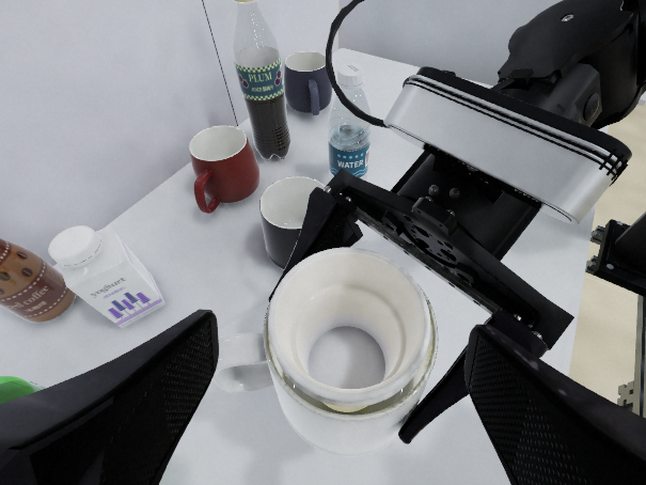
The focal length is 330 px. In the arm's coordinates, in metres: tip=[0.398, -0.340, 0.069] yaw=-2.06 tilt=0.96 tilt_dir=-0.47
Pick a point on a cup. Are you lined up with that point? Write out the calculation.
Cup: pixel (382, 314)
Going straight down, the gripper lands at: (339, 400)
Error right in the picture ≈ 0.024 m
Error up in the picture ≈ 0.039 m
Picture right, in the arm's axes = (cos(yaw), sin(yaw)) = (cos(-2.06), sin(-2.06)) = (-0.470, -0.883)
Picture up, in the arm's axes = (-sin(yaw), cos(yaw)) = (0.883, -0.470)
Move = error right × picture right + error up × picture up = 0.024 × (-0.470, -0.883) + 0.039 × (0.883, -0.470) = (0.023, -0.040) m
Target = tip + move = (0.398, -0.340) + (0.023, -0.040) = (0.421, -0.380) m
Length of the move = √(0.023² + (-0.040)²) = 0.046 m
Lined up (within 0.02 m)? 0.046 ≥ 0.02, so no
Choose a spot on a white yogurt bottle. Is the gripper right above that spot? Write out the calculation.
White yogurt bottle: pixel (134, 295)
Going straight down, the gripper lands at: (339, 400)
Error right in the picture ≈ -0.224 m
Error up in the picture ≈ 0.111 m
Picture right, in the arm's axes = (cos(yaw), sin(yaw)) = (cos(-2.06), sin(-2.06)) = (-0.470, -0.883)
Picture up, in the arm's axes = (-sin(yaw), cos(yaw)) = (0.883, -0.470)
Move = error right × picture right + error up × picture up = -0.224 × (-0.470, -0.883) + 0.111 × (0.883, -0.470) = (0.203, 0.146) m
Target = tip + move = (0.398, -0.340) + (0.203, 0.146) = (0.601, -0.194) m
Length of the move = √(0.203² + 0.146²) = 0.250 m
Lined up (within 0.02 m)? 0.250 ≥ 0.02, so no
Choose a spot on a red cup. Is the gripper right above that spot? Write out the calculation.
Red cup: pixel (237, 166)
Going straight down, the gripper lands at: (339, 400)
Error right in the picture ≈ -0.148 m
Error up in the picture ≈ 0.294 m
Picture right, in the arm's axes = (cos(yaw), sin(yaw)) = (cos(-2.06), sin(-2.06)) = (-0.470, -0.883)
Picture up, in the arm's axes = (-sin(yaw), cos(yaw)) = (0.883, -0.470)
Move = error right × picture right + error up × picture up = -0.148 × (-0.470, -0.883) + 0.294 × (0.883, -0.470) = (0.329, -0.007) m
Target = tip + move = (0.398, -0.340) + (0.329, -0.007) = (0.727, -0.347) m
Length of the move = √(0.329² + (-0.007)²) = 0.329 m
Lined up (within 0.02 m)? 0.329 ≥ 0.02, so no
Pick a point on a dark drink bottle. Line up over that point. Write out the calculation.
Dark drink bottle: pixel (252, 41)
Going straight down, the gripper lands at: (339, 400)
Error right in the picture ≈ -0.121 m
Error up in the picture ≈ 0.384 m
Picture right, in the arm's axes = (cos(yaw), sin(yaw)) = (cos(-2.06), sin(-2.06)) = (-0.470, -0.883)
Picture up, in the arm's axes = (-sin(yaw), cos(yaw)) = (0.883, -0.470)
Move = error right × picture right + error up × picture up = -0.121 × (-0.470, -0.883) + 0.384 × (0.883, -0.470) = (0.396, -0.074) m
Target = tip + move = (0.398, -0.340) + (0.396, -0.074) = (0.794, -0.414) m
Length of the move = √(0.396² + (-0.074)²) = 0.403 m
Lined up already (within 0.02 m)? 0.403 ≥ 0.02, so no
